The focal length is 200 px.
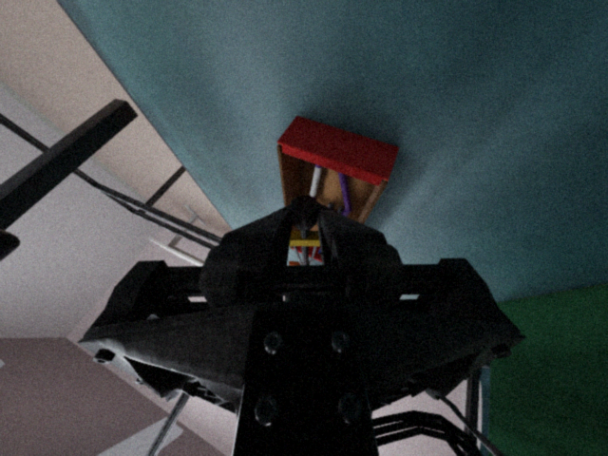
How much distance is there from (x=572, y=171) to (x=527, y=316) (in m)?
0.18

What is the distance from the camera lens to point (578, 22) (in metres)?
0.07

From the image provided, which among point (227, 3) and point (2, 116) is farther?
point (2, 116)

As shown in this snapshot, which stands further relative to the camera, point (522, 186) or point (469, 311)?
point (522, 186)

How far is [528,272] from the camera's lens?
18.4cm

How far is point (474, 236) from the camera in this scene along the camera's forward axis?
17.5cm

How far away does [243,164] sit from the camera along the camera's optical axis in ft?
0.78

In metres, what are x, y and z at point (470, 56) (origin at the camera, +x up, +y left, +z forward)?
(0.076, -0.074, 0.089)

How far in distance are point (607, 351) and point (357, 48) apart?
263 mm

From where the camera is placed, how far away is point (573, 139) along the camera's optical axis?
0.318 feet

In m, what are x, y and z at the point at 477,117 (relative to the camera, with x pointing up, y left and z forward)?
(0.058, -0.091, 0.106)

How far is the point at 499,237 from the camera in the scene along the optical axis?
0.17m

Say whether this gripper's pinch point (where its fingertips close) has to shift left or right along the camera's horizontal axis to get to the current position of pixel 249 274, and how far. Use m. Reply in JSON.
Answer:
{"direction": "left", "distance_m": 0.023}

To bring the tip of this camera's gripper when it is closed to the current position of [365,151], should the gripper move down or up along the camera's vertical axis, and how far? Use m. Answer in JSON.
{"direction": "up", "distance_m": 0.036}

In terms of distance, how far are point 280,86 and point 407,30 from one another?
0.08 meters

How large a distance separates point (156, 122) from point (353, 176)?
0.832 ft

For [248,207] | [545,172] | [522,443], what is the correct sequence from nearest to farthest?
[545,172]
[522,443]
[248,207]

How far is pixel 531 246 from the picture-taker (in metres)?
0.16

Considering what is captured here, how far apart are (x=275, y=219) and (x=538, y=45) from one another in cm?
13.4

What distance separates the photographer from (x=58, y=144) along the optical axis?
0.697 feet

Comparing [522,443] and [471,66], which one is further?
[522,443]

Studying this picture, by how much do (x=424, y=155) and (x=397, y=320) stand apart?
0.389 ft

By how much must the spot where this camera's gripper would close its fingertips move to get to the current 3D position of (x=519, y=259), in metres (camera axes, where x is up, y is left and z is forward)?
(-0.043, -0.189, 0.012)

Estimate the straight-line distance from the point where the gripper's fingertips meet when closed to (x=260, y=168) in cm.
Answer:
9.7

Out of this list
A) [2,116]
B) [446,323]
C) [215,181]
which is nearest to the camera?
[446,323]

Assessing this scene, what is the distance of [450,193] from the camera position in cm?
15.0

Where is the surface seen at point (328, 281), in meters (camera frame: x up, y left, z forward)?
(-0.023, -0.010, 0.085)
